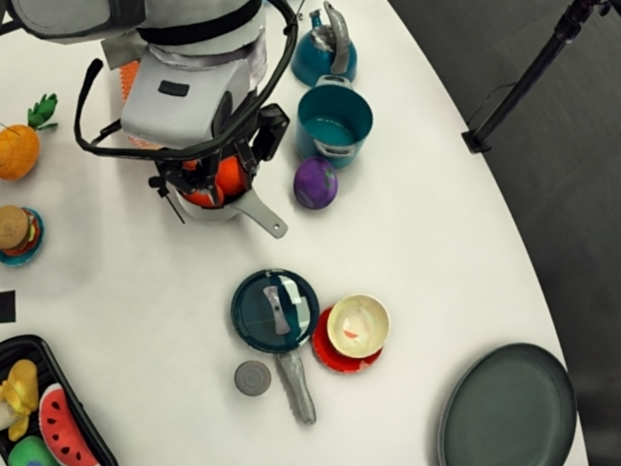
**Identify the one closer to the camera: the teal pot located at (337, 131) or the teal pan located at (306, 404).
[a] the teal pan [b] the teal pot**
a

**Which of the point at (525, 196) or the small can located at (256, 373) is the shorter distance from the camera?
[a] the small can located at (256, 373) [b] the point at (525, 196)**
a

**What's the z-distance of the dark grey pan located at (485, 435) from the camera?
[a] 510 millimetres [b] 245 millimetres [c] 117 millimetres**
a

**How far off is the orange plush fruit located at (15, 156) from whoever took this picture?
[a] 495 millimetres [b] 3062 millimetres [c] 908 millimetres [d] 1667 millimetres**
a

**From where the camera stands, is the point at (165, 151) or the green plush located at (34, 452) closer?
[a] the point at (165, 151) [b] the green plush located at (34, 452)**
a

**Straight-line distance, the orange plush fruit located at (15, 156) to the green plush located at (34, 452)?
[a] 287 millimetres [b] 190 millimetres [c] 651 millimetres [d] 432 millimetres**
d

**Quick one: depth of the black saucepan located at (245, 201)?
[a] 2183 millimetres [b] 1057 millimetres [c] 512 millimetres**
c

